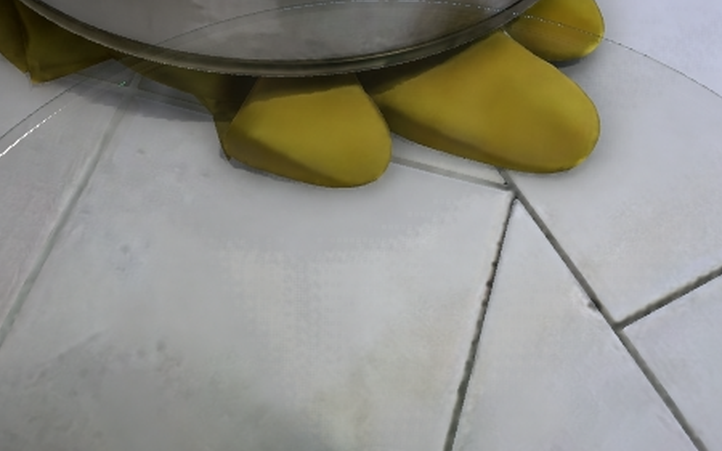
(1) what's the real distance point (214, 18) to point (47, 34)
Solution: 0.070 m
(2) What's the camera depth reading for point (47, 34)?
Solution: 0.254 m
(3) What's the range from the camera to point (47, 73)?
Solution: 0.253 m
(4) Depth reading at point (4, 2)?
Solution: 0.266 m
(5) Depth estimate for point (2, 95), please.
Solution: 0.252 m
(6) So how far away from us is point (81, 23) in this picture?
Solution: 0.225 m
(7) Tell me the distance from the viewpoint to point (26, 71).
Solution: 0.254 m
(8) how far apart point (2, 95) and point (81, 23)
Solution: 0.043 m
